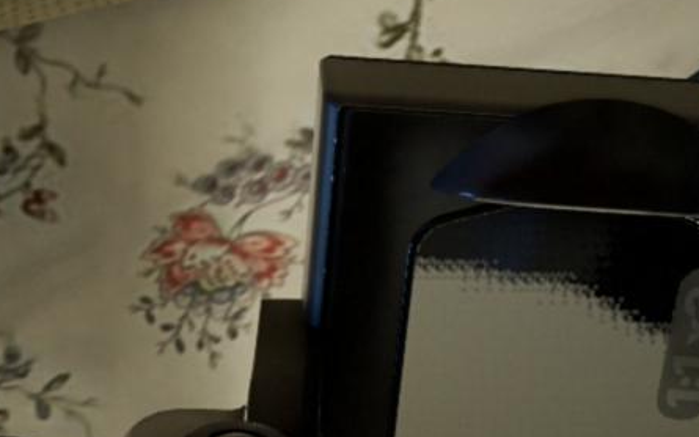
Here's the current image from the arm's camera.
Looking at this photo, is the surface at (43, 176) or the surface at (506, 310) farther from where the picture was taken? The surface at (43, 176) is deeper.
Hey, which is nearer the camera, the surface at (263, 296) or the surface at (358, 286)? The surface at (358, 286) is nearer.
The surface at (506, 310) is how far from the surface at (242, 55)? About 18.9 centimetres, straight-line.
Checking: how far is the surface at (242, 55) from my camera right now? The surface at (242, 55) sits about 32.8 centimetres away.
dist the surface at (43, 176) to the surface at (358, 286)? Roughly 18.8 centimetres in a straight line.
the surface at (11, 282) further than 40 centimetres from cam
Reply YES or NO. NO
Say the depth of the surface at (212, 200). I'd estimate 33.6 centimetres.
